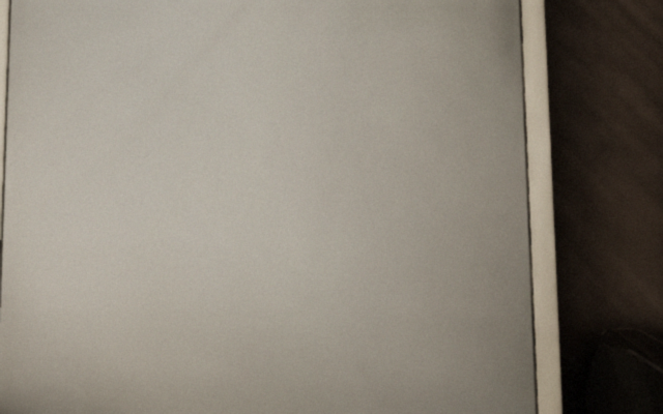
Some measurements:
camera to the surface at (x=280, y=114) distance pls
2.8 inches
Does the surface at (x=385, y=64) lie on the left-hand or right-hand side of the gripper?
Right
To point the jaws dead-on at the surface at (x=554, y=196), how much should they move horizontally and vertically in the gripper's own frame?
Right 1.6 inches, up 0.7 inches
How far should I advance the hand so its fingertips are level with the surface at (x=554, y=196)?
0.8 inches
Vertical offset of the surface at (x=280, y=114) w.r.t. gripper axis, tool frame.
Up 1.5 inches
